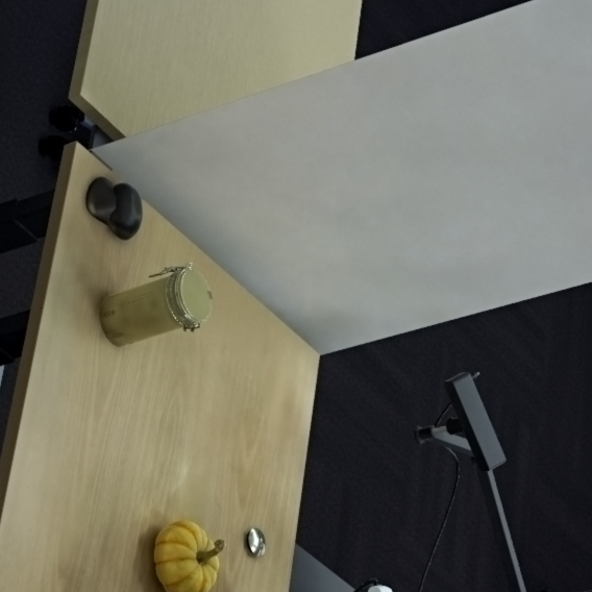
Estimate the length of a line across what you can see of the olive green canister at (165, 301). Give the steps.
Real span ≈ 18.9 cm
Endpoints: (99, 316), (211, 292)
Apparent span = √((211 − 99)² + (316 − 292)²) = 115 px
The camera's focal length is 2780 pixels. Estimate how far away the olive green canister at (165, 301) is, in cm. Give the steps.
Distance = focal length × real span ÷ apparent span = 2780 × 18.9 ÷ 115 = 456.9 cm
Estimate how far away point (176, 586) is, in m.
4.47
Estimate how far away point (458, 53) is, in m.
4.36
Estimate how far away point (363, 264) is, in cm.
487.2
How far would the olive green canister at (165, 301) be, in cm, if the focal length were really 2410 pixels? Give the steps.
Distance = focal length × real span ÷ apparent span = 2410 × 18.9 ÷ 115 = 396.1 cm
